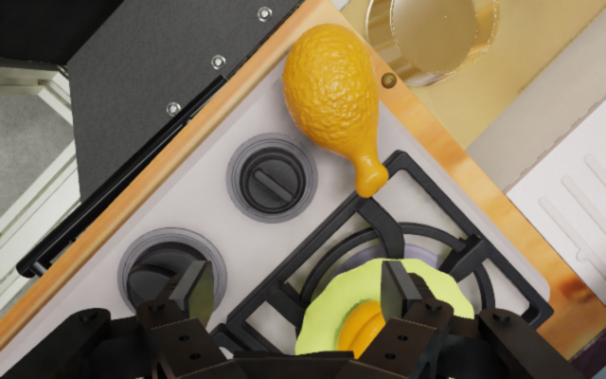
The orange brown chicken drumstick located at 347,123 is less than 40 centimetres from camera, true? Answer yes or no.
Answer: yes
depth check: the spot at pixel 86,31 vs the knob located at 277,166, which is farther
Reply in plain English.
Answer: The spot at pixel 86,31, I'd say.
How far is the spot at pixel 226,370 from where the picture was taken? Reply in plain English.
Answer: Approximately 9.5 centimetres.
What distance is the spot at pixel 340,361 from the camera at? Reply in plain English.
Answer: The camera is 11.3 centimetres from the spot at pixel 340,361.
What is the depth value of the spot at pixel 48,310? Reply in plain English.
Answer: Maybe 27.2 centimetres.
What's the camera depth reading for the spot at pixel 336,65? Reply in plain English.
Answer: I'd estimate 21.0 centimetres.
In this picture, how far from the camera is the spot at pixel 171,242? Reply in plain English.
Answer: Around 26.2 centimetres.
